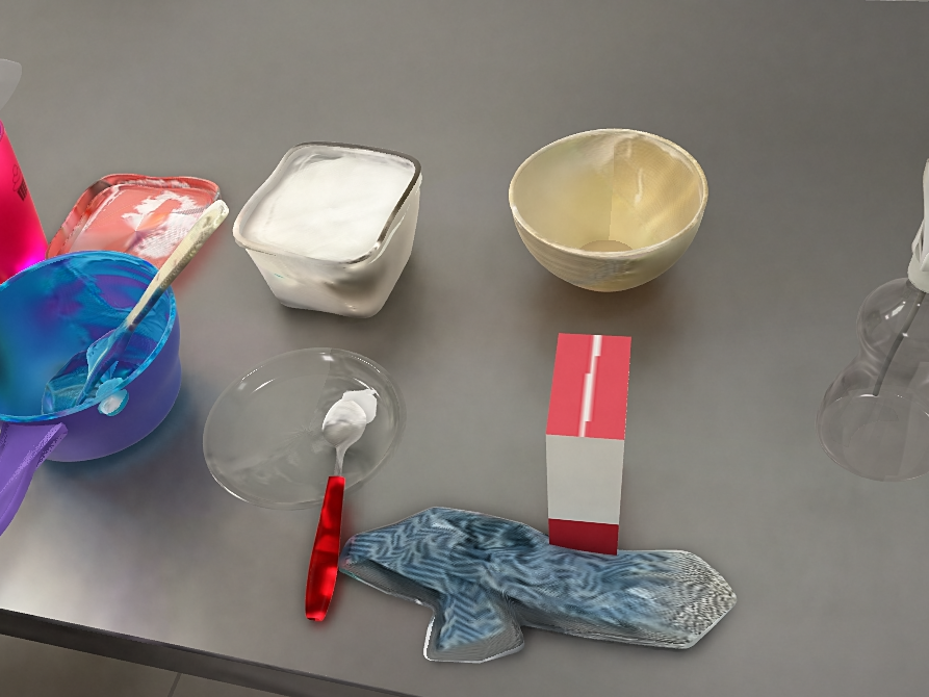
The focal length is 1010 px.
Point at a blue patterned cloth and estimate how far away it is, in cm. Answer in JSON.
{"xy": [673, 600], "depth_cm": 59.0}
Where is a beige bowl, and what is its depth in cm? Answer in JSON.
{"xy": [597, 218], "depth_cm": 81.2}
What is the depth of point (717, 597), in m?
0.596
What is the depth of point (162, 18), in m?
1.150
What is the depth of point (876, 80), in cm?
90.3
